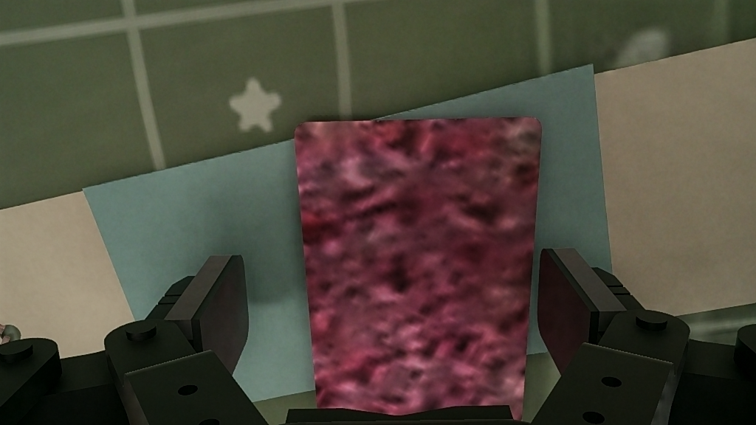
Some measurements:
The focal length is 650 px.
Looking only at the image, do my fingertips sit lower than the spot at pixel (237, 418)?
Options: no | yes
no
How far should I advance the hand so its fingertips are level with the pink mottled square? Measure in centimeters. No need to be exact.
1cm
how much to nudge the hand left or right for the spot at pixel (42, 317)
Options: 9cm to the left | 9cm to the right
9cm to the left
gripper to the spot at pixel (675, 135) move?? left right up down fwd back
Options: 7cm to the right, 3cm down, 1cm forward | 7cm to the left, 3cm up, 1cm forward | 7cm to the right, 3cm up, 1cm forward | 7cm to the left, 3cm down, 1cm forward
7cm to the right, 3cm up, 1cm forward
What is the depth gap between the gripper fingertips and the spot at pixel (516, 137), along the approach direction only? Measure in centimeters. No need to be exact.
1cm
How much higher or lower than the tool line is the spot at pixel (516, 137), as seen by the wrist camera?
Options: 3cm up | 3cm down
3cm up
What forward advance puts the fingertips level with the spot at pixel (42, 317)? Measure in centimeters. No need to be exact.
1cm
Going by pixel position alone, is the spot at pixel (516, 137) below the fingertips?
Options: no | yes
no
